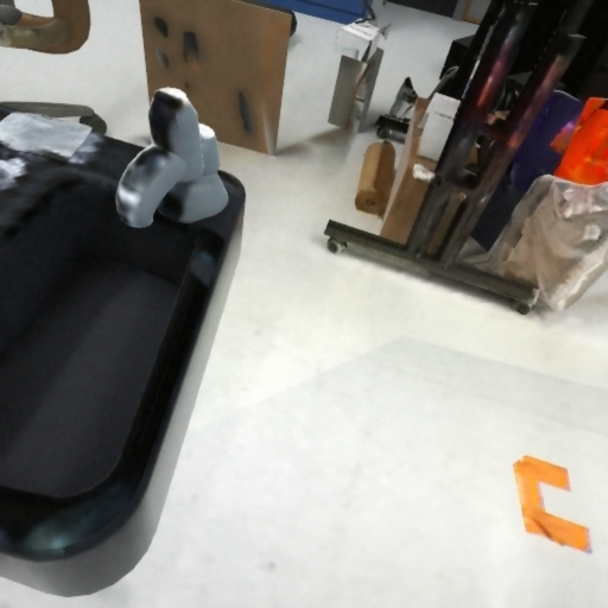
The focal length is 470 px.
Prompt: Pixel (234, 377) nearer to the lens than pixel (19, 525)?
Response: no

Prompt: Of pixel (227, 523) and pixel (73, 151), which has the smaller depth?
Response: pixel (73, 151)

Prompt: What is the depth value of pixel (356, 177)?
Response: 60.8 inches

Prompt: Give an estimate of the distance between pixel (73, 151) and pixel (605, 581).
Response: 39.3 inches

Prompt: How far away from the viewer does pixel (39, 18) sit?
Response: 38.3 inches

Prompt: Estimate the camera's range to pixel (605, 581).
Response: 31.4 inches

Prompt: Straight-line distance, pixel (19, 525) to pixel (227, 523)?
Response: 28.2 inches

